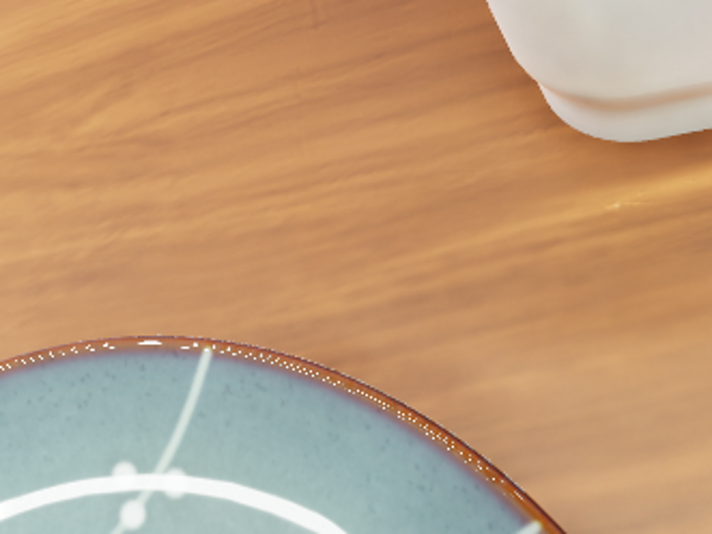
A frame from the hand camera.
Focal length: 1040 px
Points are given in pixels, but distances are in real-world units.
From the spot at pixel column 151, row 65 to the spot at pixel column 689, row 115 it is 163 millimetres.
From the spot at pixel column 399, row 26 to the spot at pixel column 308, row 80 it is 31 millimetres.
From the spot at pixel column 599, row 287 to the spot at pixel column 166, row 151 it is 132 millimetres.
Of the spot at pixel column 599, row 287 and the spot at pixel column 506, row 76, nearest the camera position is the spot at pixel column 599, row 287.
The range from the camera to the spot at pixel column 689, row 115 is 247 millimetres.
The spot at pixel column 308, row 80 has a depth from the camera of 299 millimetres.
By my estimate, the spot at pixel column 151, row 65 is 320 millimetres from the camera.
The photo places the spot at pixel column 399, row 26 at a depth of 299 millimetres.
